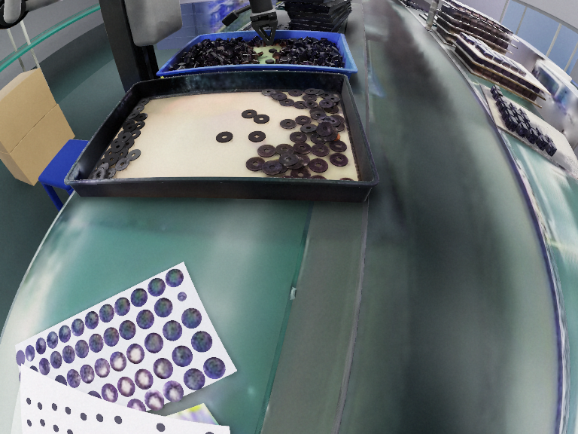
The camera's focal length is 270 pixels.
Give me the depth of the black ring tray located at 175,139.

Roughly 42.4 cm.

Check which of pixel 535,157 and the white card located at 133,365 is farther from the camera.

Pixel 535,157.

How far from the camera would you say pixel 175,108 is?

Roughly 48.2 cm.

Need to know the nearer one: pixel 267,13 or pixel 384,270.

Pixel 384,270.

Pixel 370,218 is how far from the camera?

Roughly 35.4 cm.

Which sits closer to the camera, pixel 28,105 or pixel 305,136, in this frame?

Pixel 305,136.

